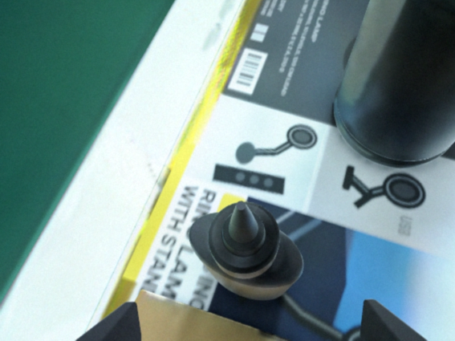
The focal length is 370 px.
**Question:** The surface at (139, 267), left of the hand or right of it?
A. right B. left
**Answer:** B

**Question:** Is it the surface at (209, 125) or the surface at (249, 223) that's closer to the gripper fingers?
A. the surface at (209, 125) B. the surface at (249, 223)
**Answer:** B

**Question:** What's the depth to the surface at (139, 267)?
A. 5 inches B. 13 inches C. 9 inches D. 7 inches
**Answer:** C

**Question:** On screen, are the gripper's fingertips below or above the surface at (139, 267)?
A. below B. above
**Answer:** A

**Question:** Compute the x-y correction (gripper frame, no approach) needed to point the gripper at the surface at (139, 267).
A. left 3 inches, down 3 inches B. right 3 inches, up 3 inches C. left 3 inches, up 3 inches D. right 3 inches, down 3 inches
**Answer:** A

